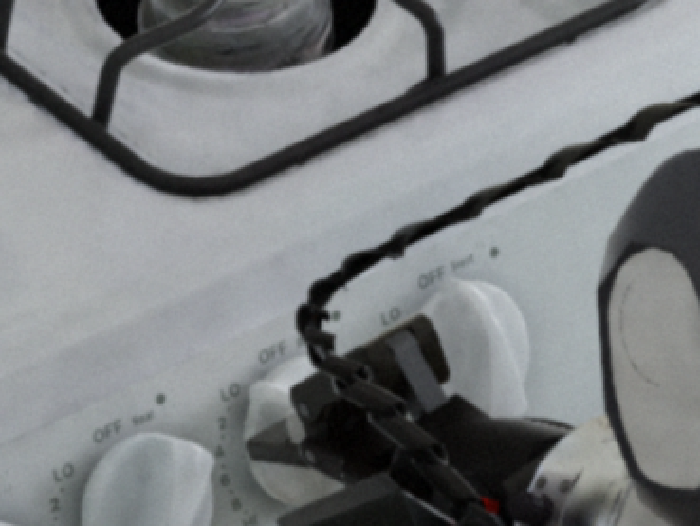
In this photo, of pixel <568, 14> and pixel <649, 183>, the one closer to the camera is pixel <649, 183>.
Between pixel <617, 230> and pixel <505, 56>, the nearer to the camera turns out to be pixel <617, 230>.
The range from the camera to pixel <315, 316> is 163 cm.
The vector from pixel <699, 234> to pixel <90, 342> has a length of 33 cm.
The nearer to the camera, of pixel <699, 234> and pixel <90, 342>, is pixel <699, 234>.
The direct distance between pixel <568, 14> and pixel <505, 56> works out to 7 cm.
